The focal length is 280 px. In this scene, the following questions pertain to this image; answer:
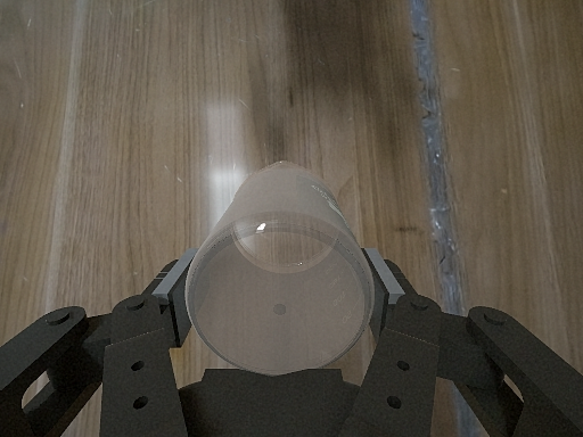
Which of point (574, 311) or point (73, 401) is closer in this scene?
point (73, 401)

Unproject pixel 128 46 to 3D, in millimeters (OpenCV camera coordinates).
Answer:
(-167, -176, 288)

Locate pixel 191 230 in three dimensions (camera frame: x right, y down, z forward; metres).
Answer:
(-0.092, 0.011, 0.261)

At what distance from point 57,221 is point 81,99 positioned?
122 mm

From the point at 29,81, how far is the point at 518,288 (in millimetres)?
508

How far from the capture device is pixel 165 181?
26.7cm

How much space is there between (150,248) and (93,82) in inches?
7.07

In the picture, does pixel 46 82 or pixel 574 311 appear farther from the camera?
pixel 46 82

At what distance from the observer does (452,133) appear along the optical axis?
0.271 m

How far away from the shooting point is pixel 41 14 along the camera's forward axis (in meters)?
0.294

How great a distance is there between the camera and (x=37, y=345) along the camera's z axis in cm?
6.9

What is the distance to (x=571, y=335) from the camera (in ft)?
0.802

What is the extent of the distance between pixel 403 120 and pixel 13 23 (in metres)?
0.413

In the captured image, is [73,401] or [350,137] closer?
[73,401]

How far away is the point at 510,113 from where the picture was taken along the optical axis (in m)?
0.274

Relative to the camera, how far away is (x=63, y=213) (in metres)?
0.264

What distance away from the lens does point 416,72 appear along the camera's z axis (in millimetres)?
281
